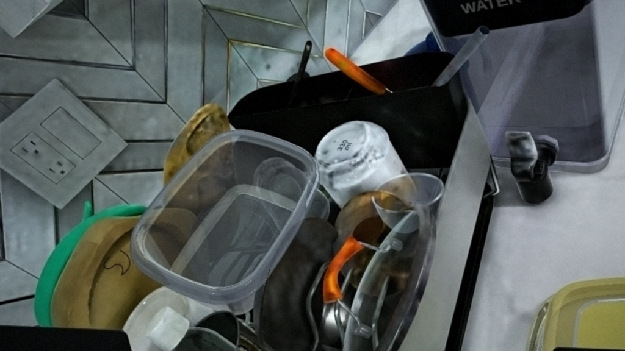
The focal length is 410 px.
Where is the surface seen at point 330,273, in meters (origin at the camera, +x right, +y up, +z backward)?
(0.013, -0.074, -0.303)

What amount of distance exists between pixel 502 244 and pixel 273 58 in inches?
20.02

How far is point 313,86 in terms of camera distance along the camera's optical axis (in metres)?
0.486

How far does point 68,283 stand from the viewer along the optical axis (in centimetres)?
31.7

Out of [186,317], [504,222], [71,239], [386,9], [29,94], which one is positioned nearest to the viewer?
[186,317]

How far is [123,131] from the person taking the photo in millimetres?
593

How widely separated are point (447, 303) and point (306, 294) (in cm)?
12.5

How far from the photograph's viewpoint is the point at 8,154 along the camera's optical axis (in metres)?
0.506

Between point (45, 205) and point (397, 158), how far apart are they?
18.50 inches

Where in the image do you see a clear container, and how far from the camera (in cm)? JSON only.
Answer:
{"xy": [217, 194], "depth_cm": 38.9}

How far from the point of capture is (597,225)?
1.187 feet

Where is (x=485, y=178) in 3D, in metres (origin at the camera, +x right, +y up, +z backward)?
(0.158, -0.003, -0.371)

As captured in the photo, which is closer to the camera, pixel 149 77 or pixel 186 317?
pixel 186 317

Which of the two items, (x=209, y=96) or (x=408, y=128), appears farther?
(x=209, y=96)

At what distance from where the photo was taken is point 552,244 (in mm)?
371

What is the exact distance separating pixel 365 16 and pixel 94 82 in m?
0.555

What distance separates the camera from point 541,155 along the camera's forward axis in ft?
1.294

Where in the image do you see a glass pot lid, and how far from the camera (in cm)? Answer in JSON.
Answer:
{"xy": [397, 285], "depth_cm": 25.2}

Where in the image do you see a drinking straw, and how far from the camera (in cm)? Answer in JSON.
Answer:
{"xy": [463, 56], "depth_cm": 30.6}

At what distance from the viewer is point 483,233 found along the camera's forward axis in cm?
39.4
